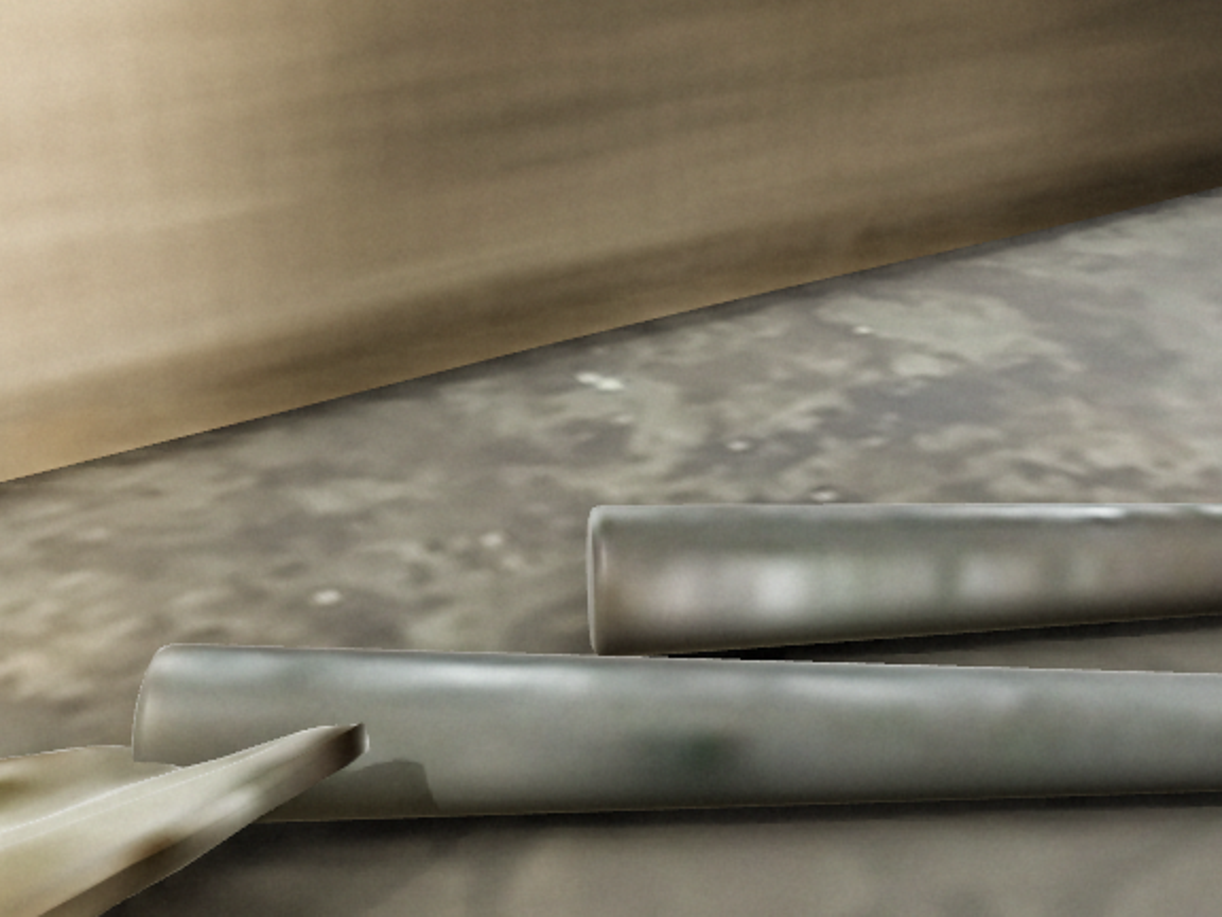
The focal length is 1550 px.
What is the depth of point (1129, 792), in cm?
16.5
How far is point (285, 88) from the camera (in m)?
0.22
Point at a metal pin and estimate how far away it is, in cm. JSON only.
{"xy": [677, 591], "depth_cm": 18.0}
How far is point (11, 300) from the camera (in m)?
0.21
